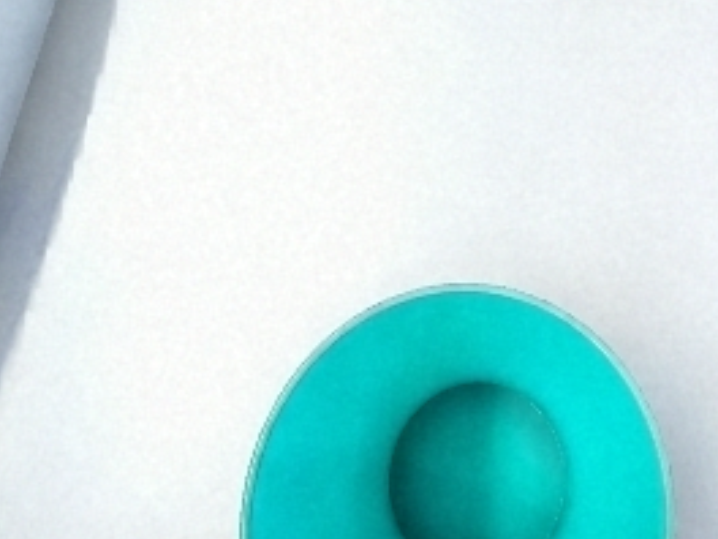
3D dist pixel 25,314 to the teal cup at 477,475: 0.105 m
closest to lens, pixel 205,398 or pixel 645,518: pixel 645,518
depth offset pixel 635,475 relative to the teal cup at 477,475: -0.055 m
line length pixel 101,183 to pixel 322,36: 0.063 m
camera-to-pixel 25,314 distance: 0.177 m
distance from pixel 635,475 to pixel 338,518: 0.047 m
